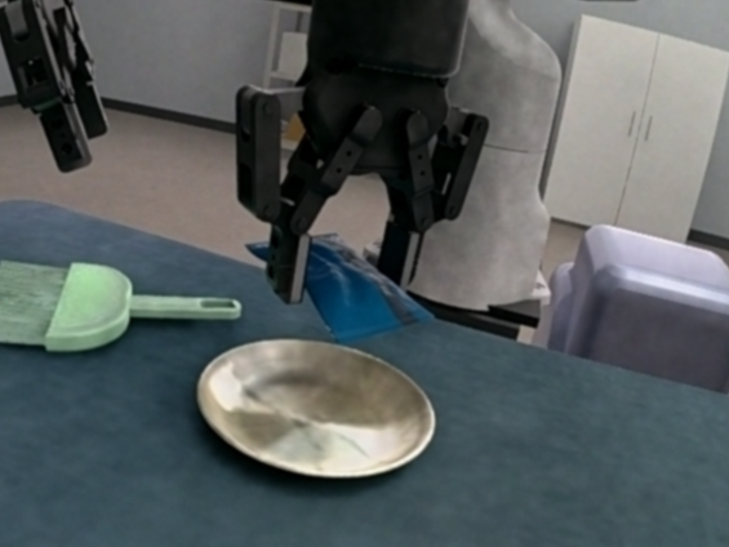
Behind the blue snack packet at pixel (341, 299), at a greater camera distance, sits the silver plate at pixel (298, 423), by 5.5 cm.
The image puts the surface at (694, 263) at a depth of 74.8 cm.
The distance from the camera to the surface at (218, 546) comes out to 28.4 cm.
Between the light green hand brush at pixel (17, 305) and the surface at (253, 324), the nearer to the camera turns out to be the light green hand brush at pixel (17, 305).
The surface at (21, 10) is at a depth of 30.2 cm.
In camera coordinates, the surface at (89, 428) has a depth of 33.8 cm.
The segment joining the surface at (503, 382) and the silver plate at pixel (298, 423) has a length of 16.7 cm.
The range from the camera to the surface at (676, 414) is 46.8 cm.
